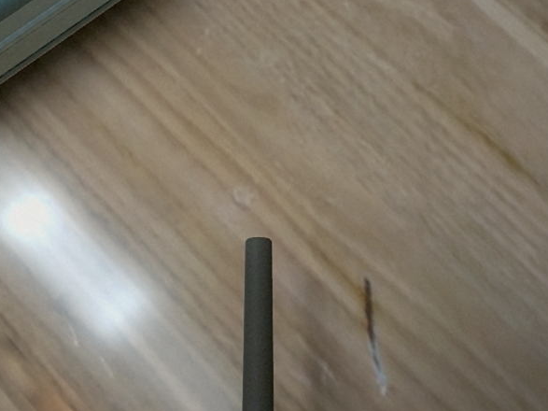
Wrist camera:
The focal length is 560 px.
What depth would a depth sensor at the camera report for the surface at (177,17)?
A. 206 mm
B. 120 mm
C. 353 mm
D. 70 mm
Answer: A
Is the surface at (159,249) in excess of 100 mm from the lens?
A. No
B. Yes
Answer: B
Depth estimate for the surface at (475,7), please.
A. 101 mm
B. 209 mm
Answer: B
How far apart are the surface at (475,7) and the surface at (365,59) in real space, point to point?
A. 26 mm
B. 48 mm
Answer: B
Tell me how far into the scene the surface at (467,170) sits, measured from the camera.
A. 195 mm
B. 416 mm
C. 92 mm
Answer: A
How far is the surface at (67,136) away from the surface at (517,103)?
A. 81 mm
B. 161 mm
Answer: B
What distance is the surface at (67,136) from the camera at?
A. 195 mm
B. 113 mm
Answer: A
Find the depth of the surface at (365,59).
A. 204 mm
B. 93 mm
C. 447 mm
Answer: A
